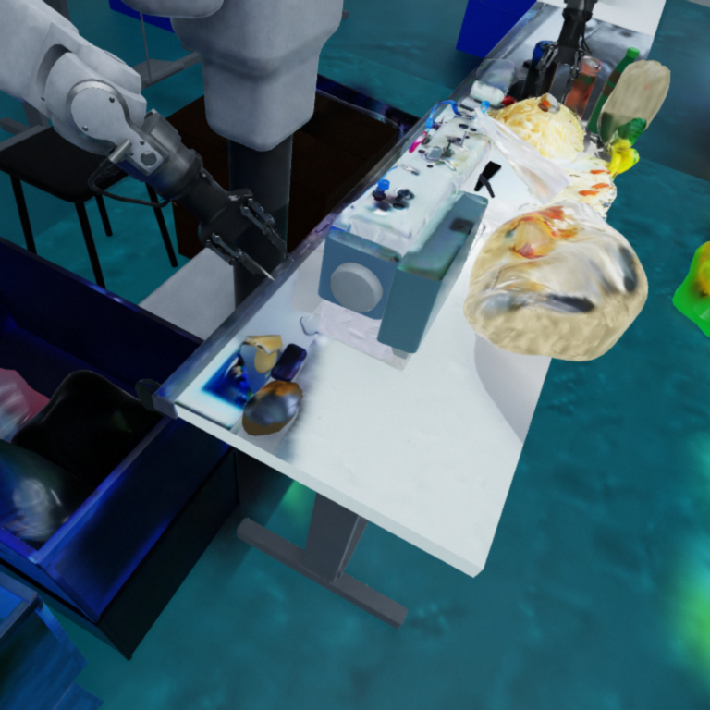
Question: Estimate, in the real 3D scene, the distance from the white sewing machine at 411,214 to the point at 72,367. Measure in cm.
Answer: around 88.9 centimeters

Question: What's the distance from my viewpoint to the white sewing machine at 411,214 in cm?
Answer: around 73.3 centimeters

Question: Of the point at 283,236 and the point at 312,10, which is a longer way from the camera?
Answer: the point at 283,236

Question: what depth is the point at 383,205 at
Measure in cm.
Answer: around 73.5 centimeters

